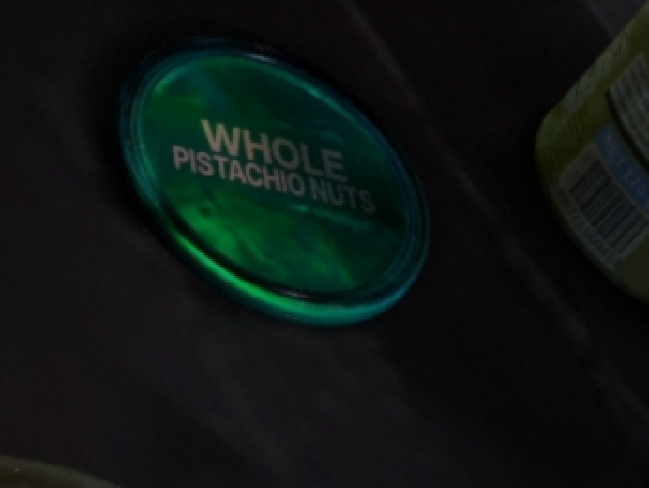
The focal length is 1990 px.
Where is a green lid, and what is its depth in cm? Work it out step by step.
Pixel: (286, 220)
Opposite edges: (130, 75), (410, 285)
Size in pixels = √((410 - 130)² + (285 - 75)²) = 350 px
Actual size ≈ 8.9 cm
Distance = focal length × actual size / size in pixels = 1990 × 8.9 / 350 = 50.6 cm
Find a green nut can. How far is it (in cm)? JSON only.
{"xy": [606, 183], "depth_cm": 54.6}
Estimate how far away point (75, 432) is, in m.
0.430
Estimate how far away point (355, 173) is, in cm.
52.3
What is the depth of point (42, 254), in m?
0.458
